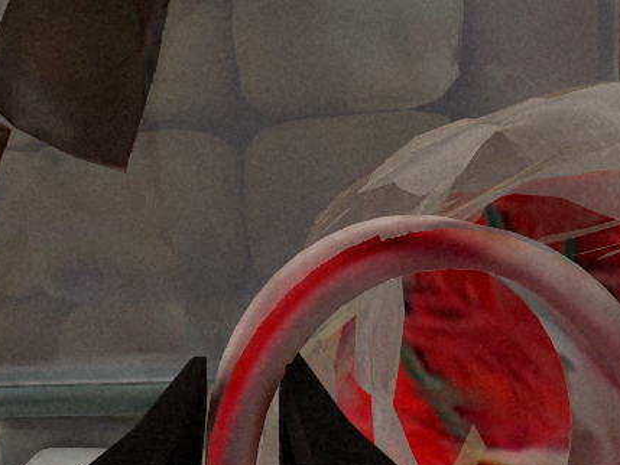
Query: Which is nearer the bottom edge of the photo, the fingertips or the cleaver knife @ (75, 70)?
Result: the fingertips
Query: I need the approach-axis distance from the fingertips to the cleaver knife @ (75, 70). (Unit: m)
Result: 0.261 m
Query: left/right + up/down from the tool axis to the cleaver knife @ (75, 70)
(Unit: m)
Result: left: 0.118 m, up: 0.021 m
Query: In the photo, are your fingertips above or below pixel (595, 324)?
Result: below
